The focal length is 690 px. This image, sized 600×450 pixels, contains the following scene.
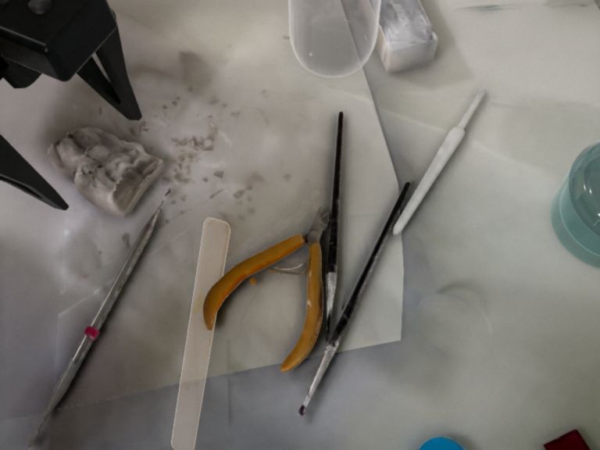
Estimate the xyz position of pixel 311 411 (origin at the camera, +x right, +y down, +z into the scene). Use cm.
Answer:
(0.7, 10.7, 39.8)

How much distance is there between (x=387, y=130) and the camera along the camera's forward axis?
1.582ft

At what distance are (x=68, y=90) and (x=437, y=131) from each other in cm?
26.5

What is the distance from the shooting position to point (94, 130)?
45.7cm

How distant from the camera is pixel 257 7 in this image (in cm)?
53.1

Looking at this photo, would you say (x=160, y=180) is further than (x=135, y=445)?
Yes

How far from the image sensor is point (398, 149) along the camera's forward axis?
1.559 ft

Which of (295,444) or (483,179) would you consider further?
(483,179)

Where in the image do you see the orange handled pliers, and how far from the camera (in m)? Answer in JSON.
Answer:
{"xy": [242, 271], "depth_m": 0.423}

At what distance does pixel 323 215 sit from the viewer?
45.2 centimetres

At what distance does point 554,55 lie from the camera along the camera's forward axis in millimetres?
510

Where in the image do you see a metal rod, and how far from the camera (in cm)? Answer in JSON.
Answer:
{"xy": [68, 375], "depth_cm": 39.9}

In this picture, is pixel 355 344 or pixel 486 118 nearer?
pixel 355 344

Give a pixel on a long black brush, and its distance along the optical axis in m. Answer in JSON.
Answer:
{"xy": [324, 361], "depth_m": 0.403}

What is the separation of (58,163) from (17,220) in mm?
45

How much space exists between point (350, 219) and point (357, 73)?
0.12m

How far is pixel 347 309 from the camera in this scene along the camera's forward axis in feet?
1.37

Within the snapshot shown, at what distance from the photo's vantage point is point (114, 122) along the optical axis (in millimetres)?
485

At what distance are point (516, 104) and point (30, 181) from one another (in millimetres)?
329

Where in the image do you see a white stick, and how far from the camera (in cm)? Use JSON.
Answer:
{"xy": [455, 133], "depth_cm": 47.4}

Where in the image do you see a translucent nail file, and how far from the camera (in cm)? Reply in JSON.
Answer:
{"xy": [197, 380], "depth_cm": 40.1}

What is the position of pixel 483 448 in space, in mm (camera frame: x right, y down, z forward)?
(104, 126, 388)

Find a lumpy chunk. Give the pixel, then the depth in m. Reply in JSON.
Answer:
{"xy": [91, 160], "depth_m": 0.446}
